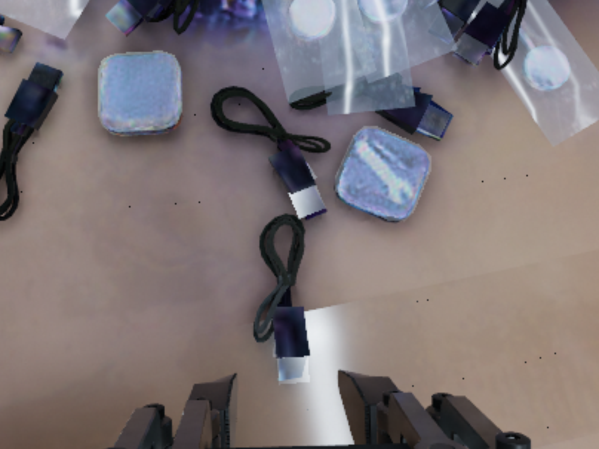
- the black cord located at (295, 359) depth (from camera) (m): 0.256
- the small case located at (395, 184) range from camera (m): 0.270
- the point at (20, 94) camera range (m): 0.264
